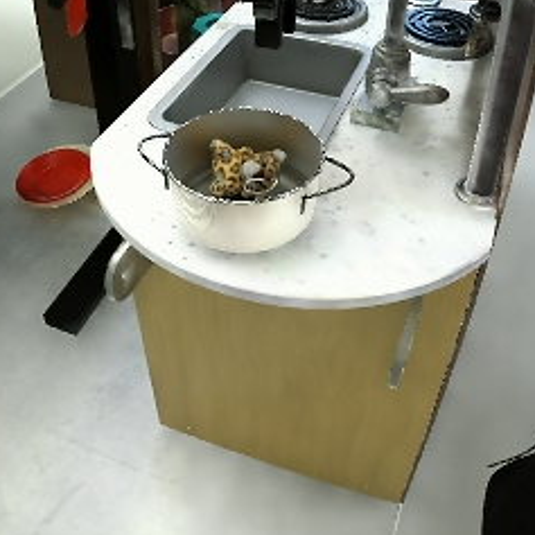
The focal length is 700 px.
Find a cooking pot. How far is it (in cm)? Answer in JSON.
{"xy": [253, 125], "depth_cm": 60.9}
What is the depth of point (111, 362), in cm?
113.9
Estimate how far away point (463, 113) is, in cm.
71.2
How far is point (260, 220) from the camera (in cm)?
51.7
